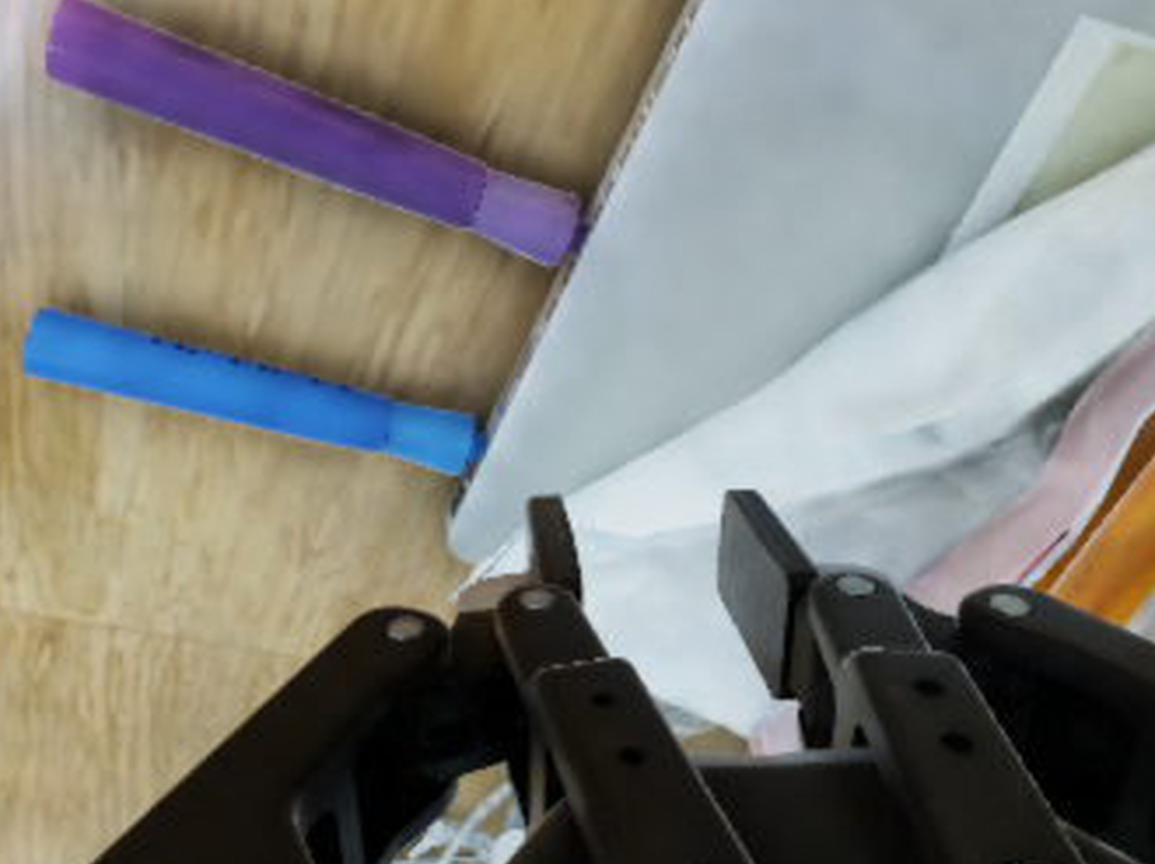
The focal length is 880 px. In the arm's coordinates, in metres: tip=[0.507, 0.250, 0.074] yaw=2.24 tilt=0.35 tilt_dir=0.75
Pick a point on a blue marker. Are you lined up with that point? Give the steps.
Blue marker: pixel (236, 397)
Spot straight below the gripper: (582, 338)
Error right in the image ≈ -0.090 m
Error up in the image ≈ -0.013 m
Image right, in the arm's axes = (cos(yaw), sin(yaw)) = (cos(2.24), sin(2.24)) = (-0.620, 0.784)
Image up, in the arm's axes = (-sin(yaw), cos(yaw)) = (-0.784, -0.620)
Move = error right × image right + error up × image up = -0.090 × (-0.620, 0.784) + (-0.013) × (-0.784, -0.620) = (0.066, -0.062) m
Target = tip + move = (0.507, 0.250) + (0.066, -0.062) = (0.573, 0.188) m
Distance to move = √(0.066² + (-0.062)²) = 0.091 m
Lined up (within 0.02 m)? 0.091 ≥ 0.02, so no
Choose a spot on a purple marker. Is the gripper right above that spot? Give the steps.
Purple marker: pixel (239, 113)
Spot straight below the gripper: (582, 338)
Error right in the image ≈ -0.076 m
Error up in the image ≈ 0.060 m
Image right, in the arm's axes = (cos(yaw), sin(yaw)) = (cos(2.24), sin(2.24)) = (-0.620, 0.784)
Image up, in the arm's axes = (-sin(yaw), cos(yaw)) = (-0.784, -0.620)
Move = error right × image right + error up × image up = -0.076 × (-0.620, 0.784) + 0.060 × (-0.784, -0.620) = (0.000, -0.097) m
Target = tip + move = (0.507, 0.250) + (0.000, -0.097) = (0.507, 0.153) m
Distance to move = √(0.000² + (-0.097)²) = 0.097 m
Lined up (within 0.02 m)? 0.097 ≥ 0.02, so no
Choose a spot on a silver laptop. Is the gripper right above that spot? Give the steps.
Silver laptop: pixel (806, 96)
Spot straight below the gripper: (582, 338)
Error right in the image ≈ 0.046 m
Error up in the image ≈ 0.060 m
Image right, in the arm's axes = (cos(yaw), sin(yaw)) = (cos(2.24), sin(2.24)) = (-0.620, 0.784)
Image up, in the arm's axes = (-sin(yaw), cos(yaw)) = (-0.784, -0.620)
Move = error right × image right + error up × image up = 0.046 × (-0.620, 0.784) + 0.060 × (-0.784, -0.620) = (-0.076, -0.001) m
Target = tip + move = (0.507, 0.250) + (-0.076, -0.001) = (0.431, 0.249) m
Distance to move = √((-0.076)² + (-0.001)²) = 0.076 m
Lined up (within 0.02 m)? 0.076 ≥ 0.02, so no
